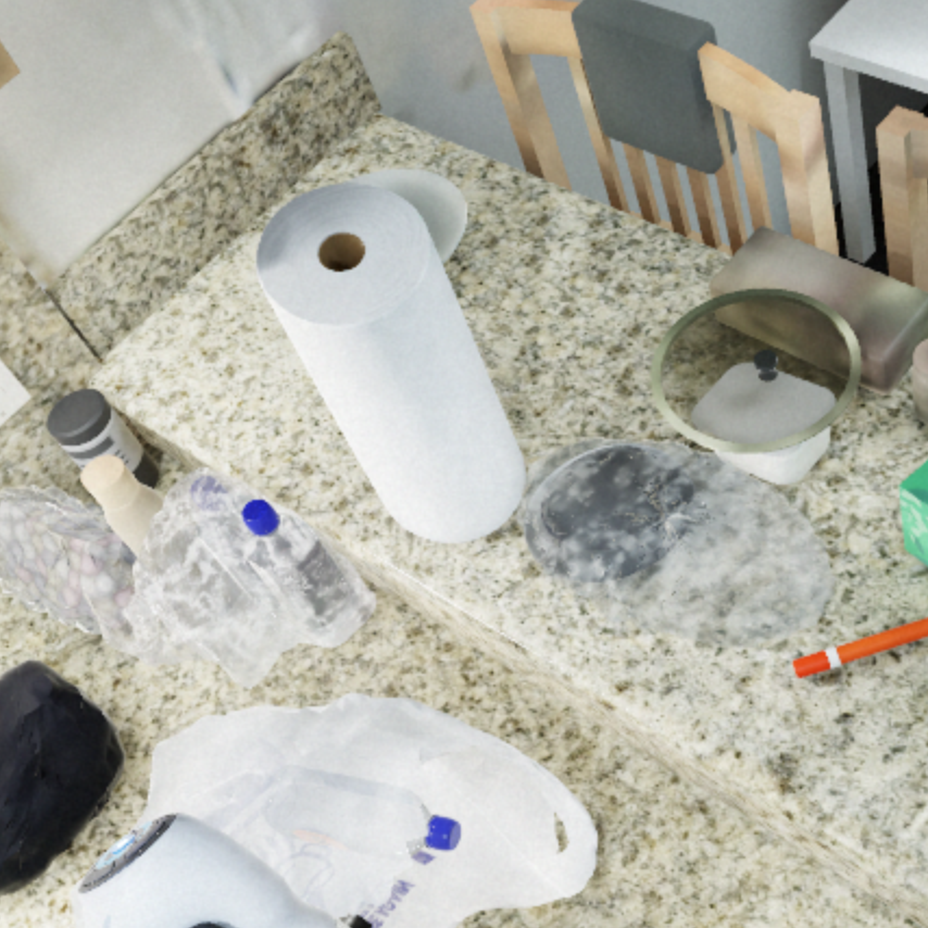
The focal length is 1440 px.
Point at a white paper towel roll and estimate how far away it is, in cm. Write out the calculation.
Pixel: (337, 290)
Opposite edges: (310, 190), (484, 536)
Apparent span = sqrt((484 - 310)**2 + (536 - 190)**2) = 387 px
True span ~ 33.7 cm
Distance from the camera = focal length * true span / apparent span = 1440 * 33.7 / 387 = 125.4 cm
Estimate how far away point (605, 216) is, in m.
1.562
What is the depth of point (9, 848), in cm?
134.0
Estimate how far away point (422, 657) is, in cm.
144.7
